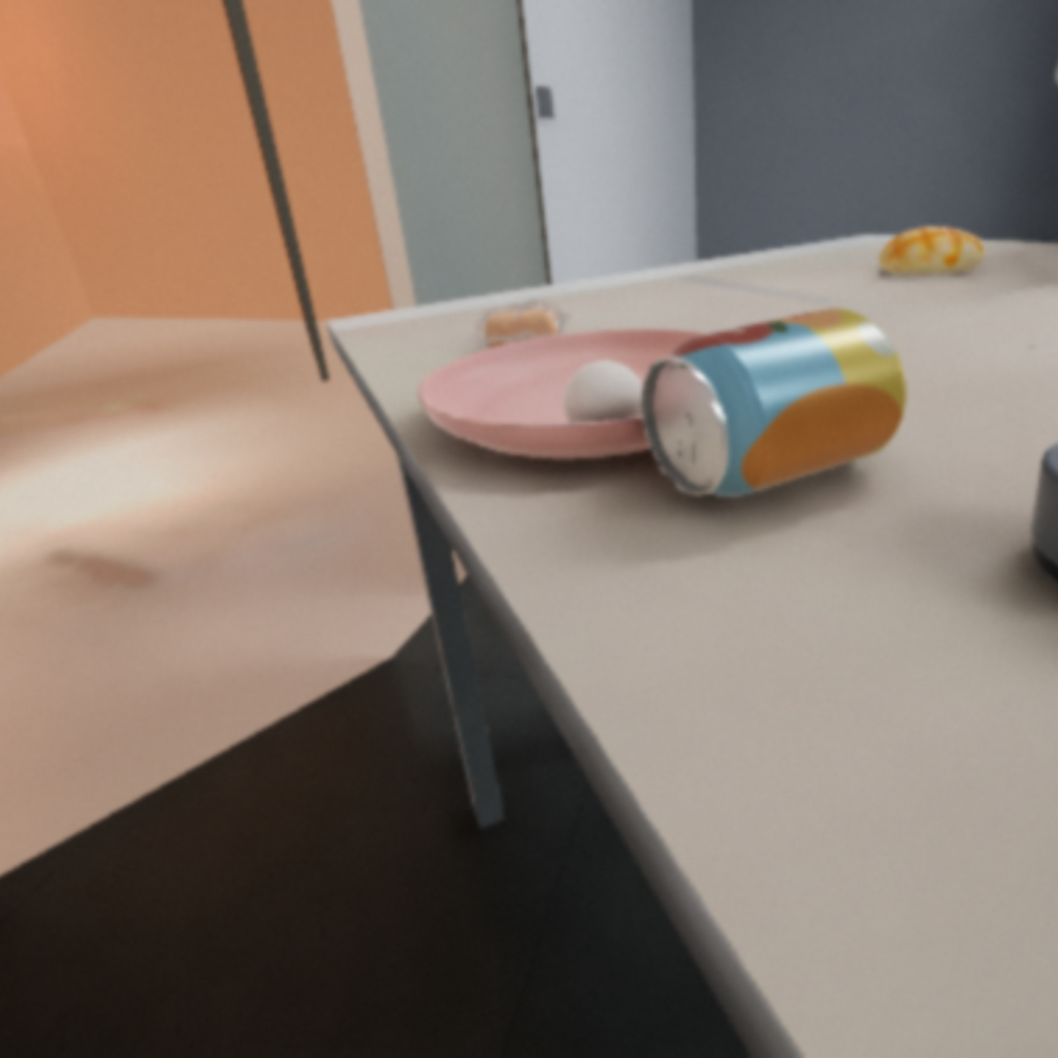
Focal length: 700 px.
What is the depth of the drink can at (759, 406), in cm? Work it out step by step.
Actual size ≈ 10.3 cm
Edges: (644, 431), (903, 376)
Size in pixels = √((903 − 644)² + (431 − 376)²) = 265 px
Depth = focal length × actual size ÷ size in pixels = 700 × 10.3 ÷ 265 = 27.2 cm
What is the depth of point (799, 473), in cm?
27.2
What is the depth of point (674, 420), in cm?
27.8
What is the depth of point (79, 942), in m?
1.00
